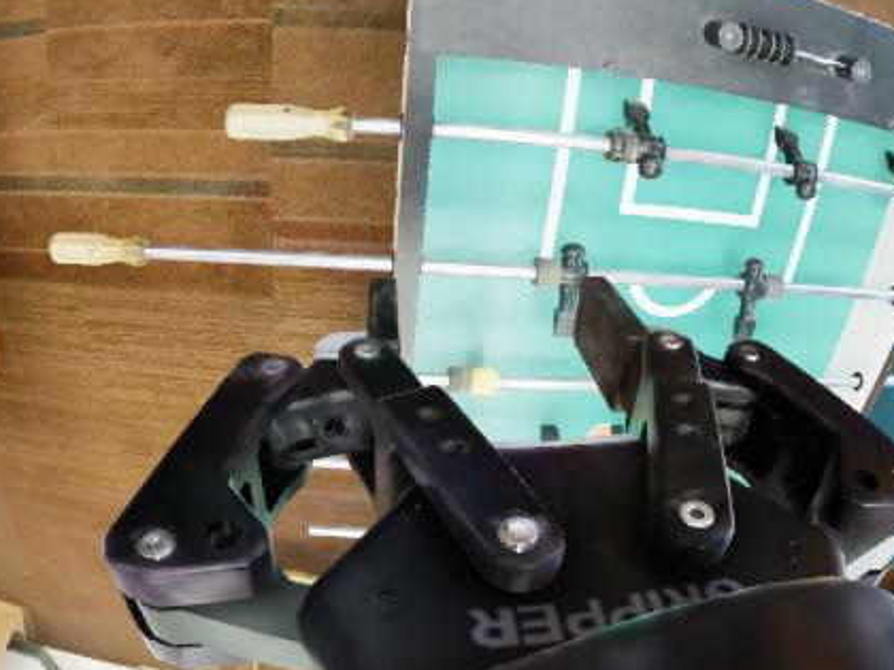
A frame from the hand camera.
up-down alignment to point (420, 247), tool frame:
down by 6 inches
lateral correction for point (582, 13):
right
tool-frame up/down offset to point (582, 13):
up by 4 inches
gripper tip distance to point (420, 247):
17 inches
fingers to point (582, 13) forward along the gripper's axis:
15 inches
